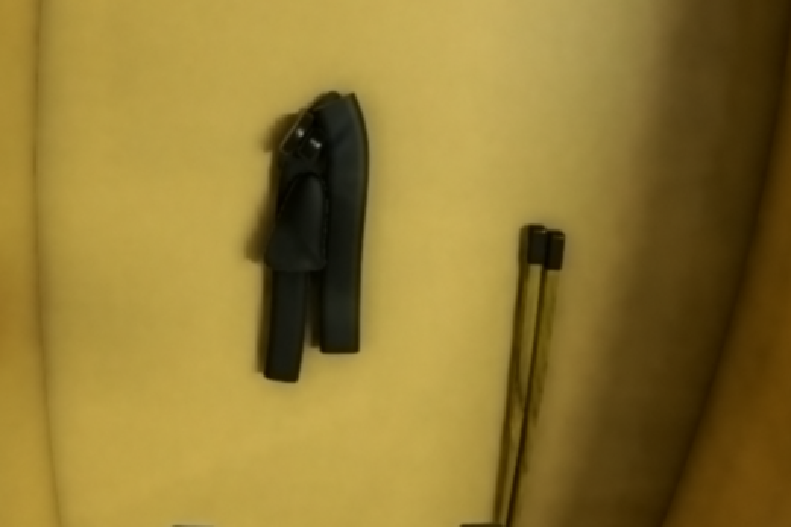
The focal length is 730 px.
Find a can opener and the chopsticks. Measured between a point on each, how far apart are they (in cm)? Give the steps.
Can opener: at (316, 236), depth ≈ 30.9 cm
Chopsticks: at (550, 265), depth ≈ 32.0 cm
Difference in the image plane ≈ 10.6 cm
Depth difference = 32.0 - 30.9 = 1.1 cm
Straight-line distance = √(difference in the image plane² + depth difference²) = √(10.6² + 1.1²) = 10.7 cm
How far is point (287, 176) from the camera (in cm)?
31.0
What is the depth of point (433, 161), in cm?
31.8
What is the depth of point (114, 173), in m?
0.33
